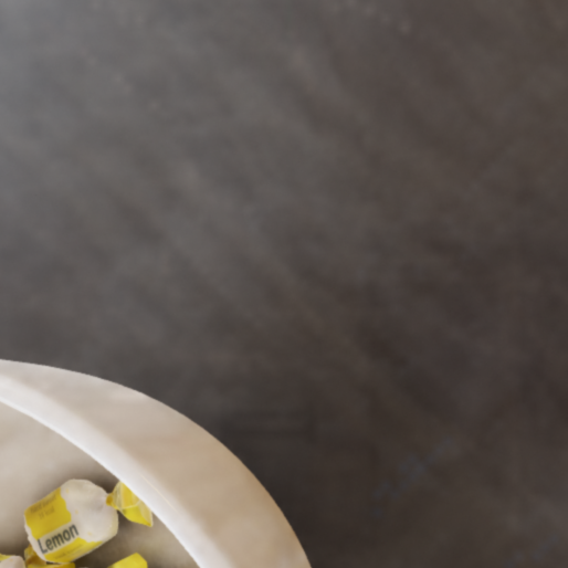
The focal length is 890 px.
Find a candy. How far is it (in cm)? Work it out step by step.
Position in the image: (75, 514)
Edge pixels: (63, 484), (93, 550)
Apparent size = √((93 - 63)² + (550 - 484)²) = 72 px
Real size ≈ 1.8 cm
Distance from the camera = focal length × real size / apparent size = 890 × 1.8 / 72 = 22.2 cm
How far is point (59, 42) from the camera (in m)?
0.252
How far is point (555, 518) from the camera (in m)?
0.236
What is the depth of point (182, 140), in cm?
24.7
